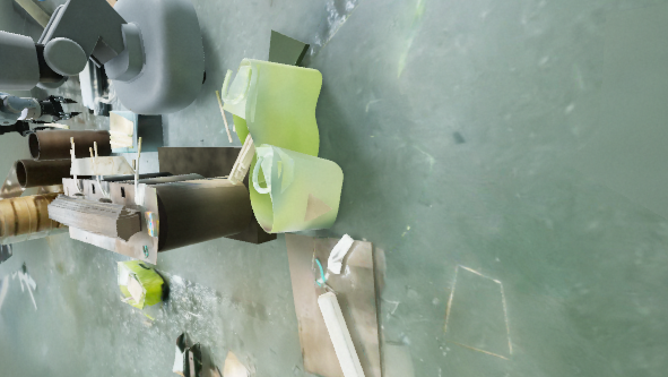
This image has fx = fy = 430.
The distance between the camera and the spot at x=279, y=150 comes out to five feet.
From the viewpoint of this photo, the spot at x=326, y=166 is five feet away.
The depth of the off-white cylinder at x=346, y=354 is five feet.
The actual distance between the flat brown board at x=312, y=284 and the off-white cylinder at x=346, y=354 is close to one foot.
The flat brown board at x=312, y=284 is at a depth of six feet.
